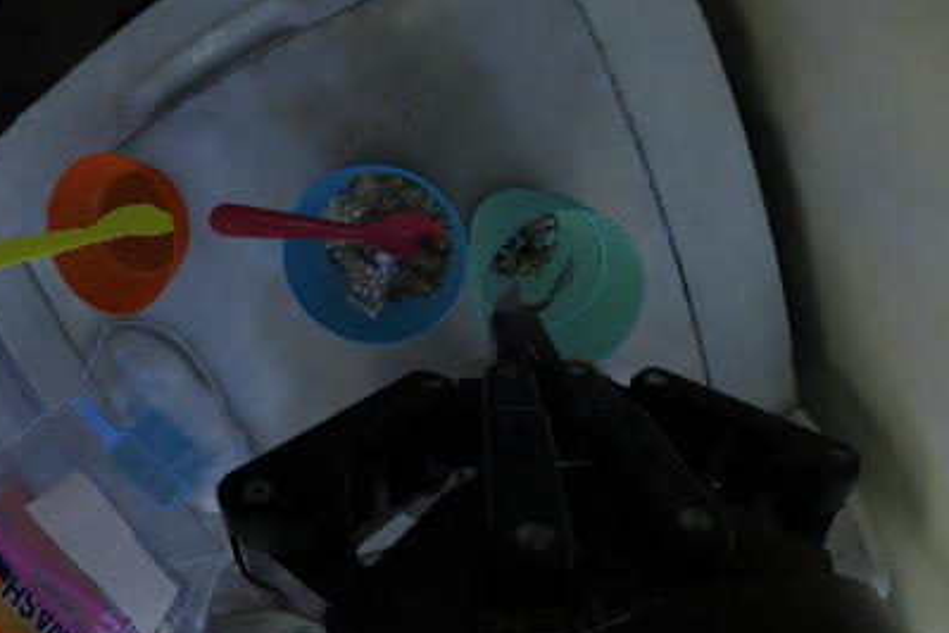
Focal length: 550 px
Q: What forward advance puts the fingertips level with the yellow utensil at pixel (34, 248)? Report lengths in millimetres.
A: The yellow utensil at pixel (34, 248) lies ahead of the gripper tips, along the gripper axis, by 176 millimetres.
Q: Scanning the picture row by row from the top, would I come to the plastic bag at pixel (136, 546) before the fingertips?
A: No.
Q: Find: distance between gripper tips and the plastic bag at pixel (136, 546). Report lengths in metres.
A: The separation between the fingertips and the plastic bag at pixel (136, 546) measures 0.310 metres.
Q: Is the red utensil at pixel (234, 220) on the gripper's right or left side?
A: To reach the red utensil at pixel (234, 220), the hand has to go left.
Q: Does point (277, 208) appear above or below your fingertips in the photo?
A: In the photo, point (277, 208) is above the fingertips.
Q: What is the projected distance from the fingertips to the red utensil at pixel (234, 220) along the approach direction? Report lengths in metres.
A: To be level with the red utensil at pixel (234, 220), the gripper must still advance 0.158 metres.
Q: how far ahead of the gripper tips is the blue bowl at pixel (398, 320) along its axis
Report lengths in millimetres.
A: The forward offset of the blue bowl at pixel (398, 320) from the gripper's fingertips along the gripper's axis is 200 millimetres.
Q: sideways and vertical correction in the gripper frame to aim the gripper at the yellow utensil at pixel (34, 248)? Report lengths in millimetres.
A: To center the yellow utensil at pixel (34, 248) on the tool axis, the gripper moves 317 millimetres left and 14 millimetres down.
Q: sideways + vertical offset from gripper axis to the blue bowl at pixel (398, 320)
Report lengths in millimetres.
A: Aligning the claw with the blue bowl at pixel (398, 320) in the gripper's own frame takes 43 millimetres left and 78 millimetres down.
